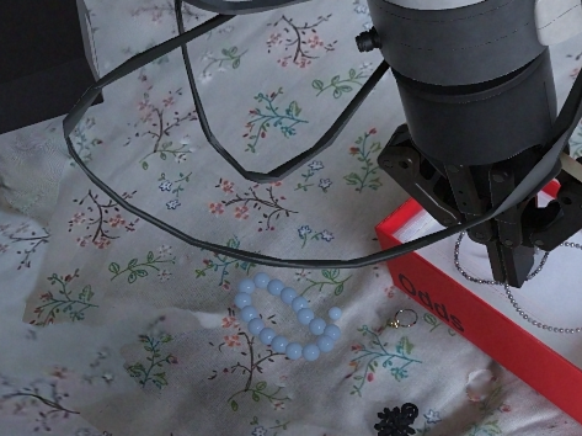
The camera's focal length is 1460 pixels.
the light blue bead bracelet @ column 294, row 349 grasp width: 4.0 cm.
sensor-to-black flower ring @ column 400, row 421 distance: 86.2 cm.
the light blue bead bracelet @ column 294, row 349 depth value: 91.2 cm.
